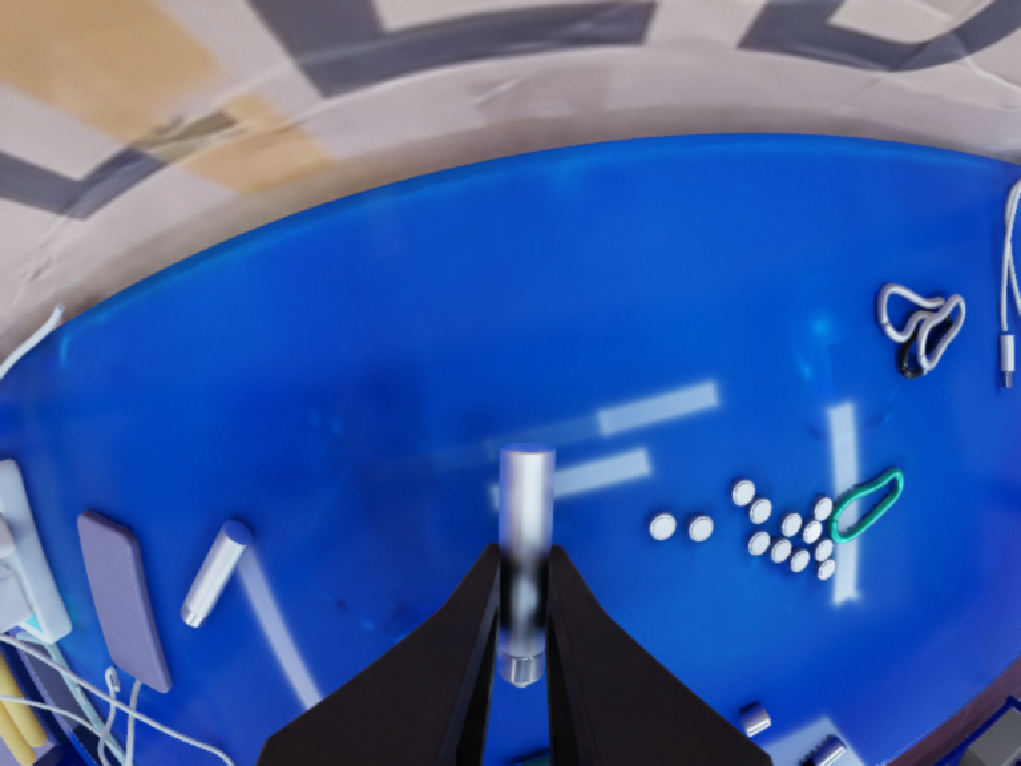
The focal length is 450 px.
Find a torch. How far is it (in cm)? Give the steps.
Position in the image: (527, 568)
Opposite edges: (499, 548), (550, 550)
Size in pixels = √((550 - 499)² + (550 - 548)²) = 51 px
True size ≈ 1.1 cm
Distance = focal length × true size / size in pixels = 450 × 1.1 / 51 = 9.7 cm
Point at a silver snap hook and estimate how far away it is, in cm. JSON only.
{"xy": [882, 298], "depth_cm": 13.0}
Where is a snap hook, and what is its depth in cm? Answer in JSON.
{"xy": [941, 313], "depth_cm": 12.0}
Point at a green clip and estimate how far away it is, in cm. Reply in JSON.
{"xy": [834, 521], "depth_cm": 13.4}
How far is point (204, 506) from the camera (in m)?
0.146
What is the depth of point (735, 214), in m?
0.134
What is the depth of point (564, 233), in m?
0.137
